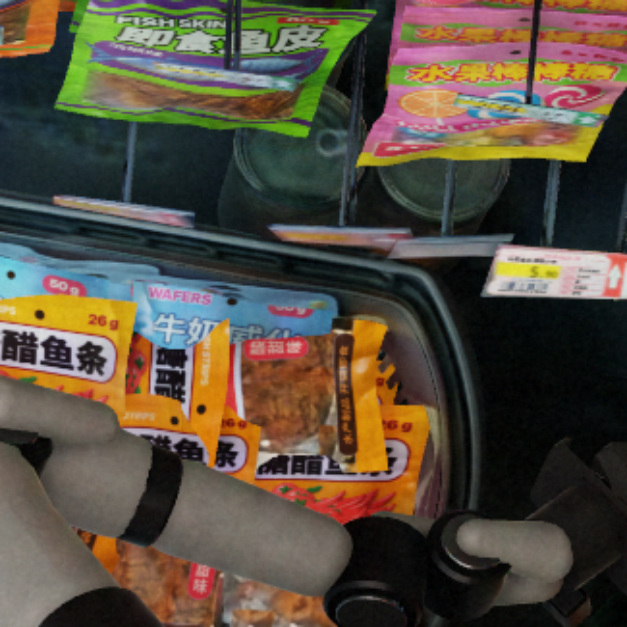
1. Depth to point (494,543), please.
roughly 2.5 meters
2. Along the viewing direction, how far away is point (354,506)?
roughly 3.0 meters
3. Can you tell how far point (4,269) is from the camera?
roughly 3.0 meters
